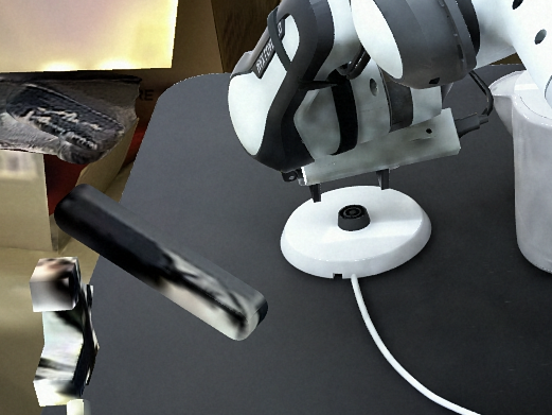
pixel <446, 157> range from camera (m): 2.69
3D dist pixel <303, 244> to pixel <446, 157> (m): 0.20
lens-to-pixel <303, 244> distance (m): 2.57
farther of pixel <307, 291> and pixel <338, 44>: pixel <307, 291>
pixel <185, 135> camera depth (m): 2.79
